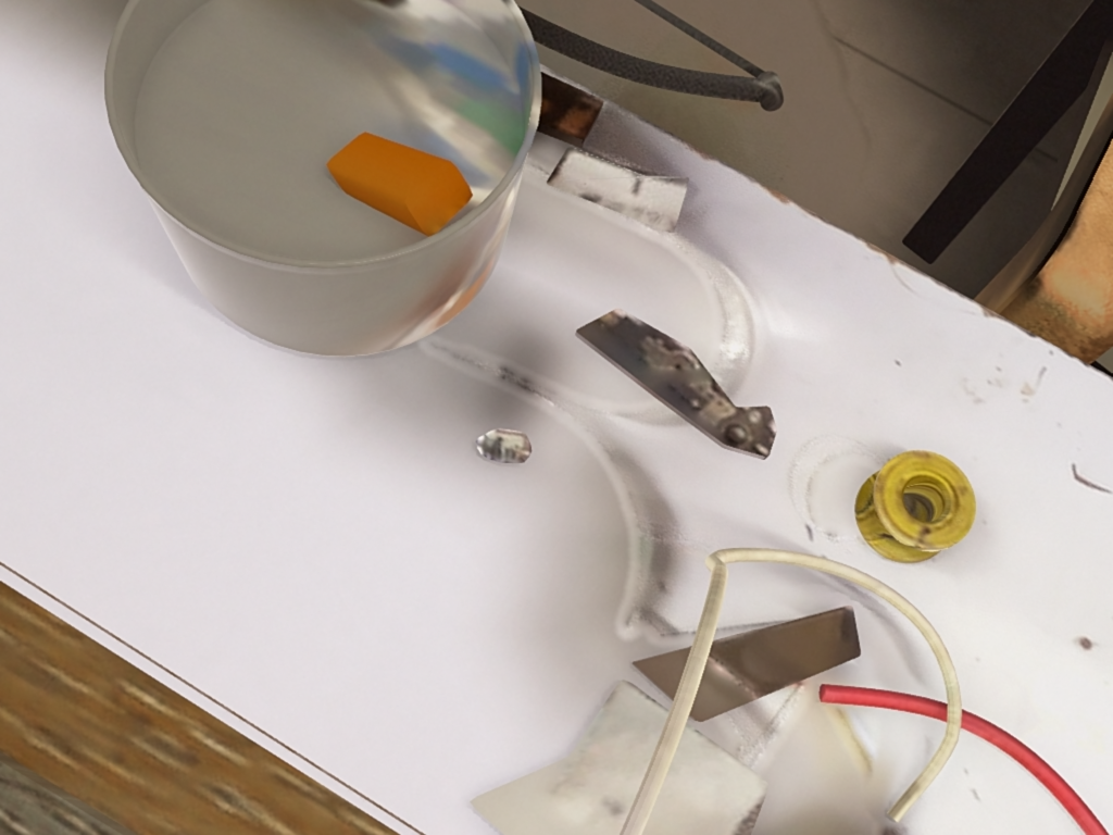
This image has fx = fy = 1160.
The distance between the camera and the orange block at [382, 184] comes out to 0.32 m.
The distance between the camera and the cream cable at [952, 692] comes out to 0.33 m.
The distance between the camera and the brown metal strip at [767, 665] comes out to 0.34 m.
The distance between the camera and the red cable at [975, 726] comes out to 0.34 m.
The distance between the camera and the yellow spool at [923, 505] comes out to 0.36 m.
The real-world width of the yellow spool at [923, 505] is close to 0.04 m.
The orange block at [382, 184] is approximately 0.02 m in width.
